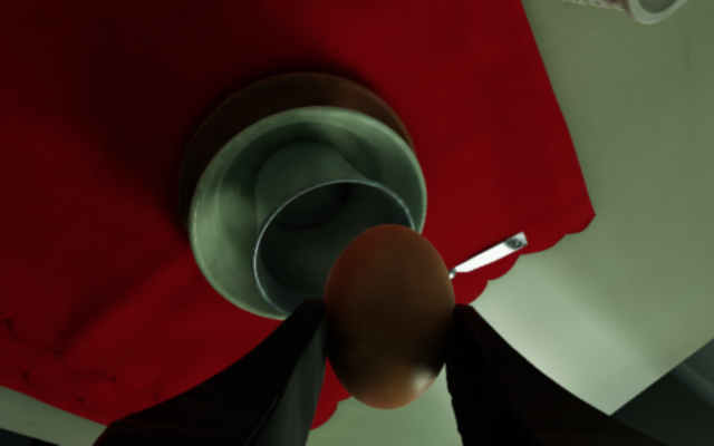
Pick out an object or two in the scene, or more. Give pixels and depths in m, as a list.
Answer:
- brown egg (404, 282): 0.106 m
- table knife (518, 241): 0.347 m

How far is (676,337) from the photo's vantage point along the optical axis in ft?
1.791

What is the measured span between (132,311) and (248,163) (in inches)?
4.98

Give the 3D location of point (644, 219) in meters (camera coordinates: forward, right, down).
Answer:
(0.399, 0.284, -0.004)

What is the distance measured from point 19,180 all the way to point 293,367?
8.12 inches

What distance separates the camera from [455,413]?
11.0 centimetres

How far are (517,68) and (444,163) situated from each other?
2.95 inches

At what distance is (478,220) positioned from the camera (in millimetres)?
323

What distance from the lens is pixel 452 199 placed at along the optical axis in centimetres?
30.4

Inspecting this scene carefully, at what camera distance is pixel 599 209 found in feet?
1.217

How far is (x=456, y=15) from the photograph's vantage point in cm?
23.6

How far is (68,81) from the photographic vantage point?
0.640ft

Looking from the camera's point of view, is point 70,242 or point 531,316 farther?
point 531,316

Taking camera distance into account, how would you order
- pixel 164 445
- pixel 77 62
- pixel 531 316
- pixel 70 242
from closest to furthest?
pixel 164 445 < pixel 77 62 < pixel 70 242 < pixel 531 316

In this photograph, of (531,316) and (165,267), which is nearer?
(165,267)

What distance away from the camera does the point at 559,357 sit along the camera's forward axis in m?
0.475

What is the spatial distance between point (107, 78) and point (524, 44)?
236 mm

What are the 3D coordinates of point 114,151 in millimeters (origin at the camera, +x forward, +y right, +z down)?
(215, -129, -38)
